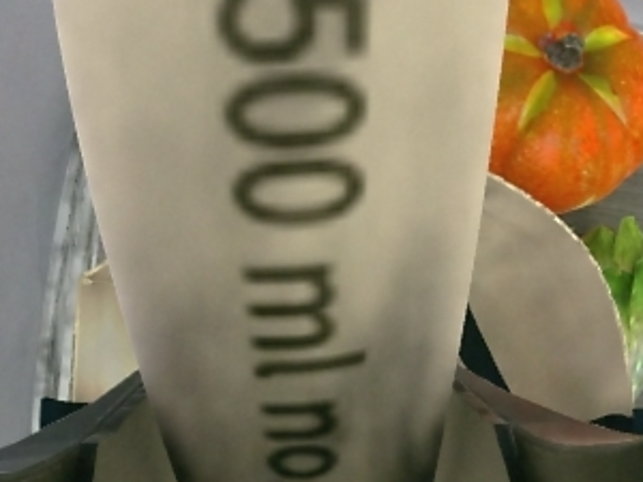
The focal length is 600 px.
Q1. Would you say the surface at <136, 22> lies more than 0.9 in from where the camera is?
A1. Yes

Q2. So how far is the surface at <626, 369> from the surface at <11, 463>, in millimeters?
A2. Straight line: 259 mm.

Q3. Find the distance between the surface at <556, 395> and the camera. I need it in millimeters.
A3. Somewhere near 332 mm.

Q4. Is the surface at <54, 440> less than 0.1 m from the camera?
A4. Yes

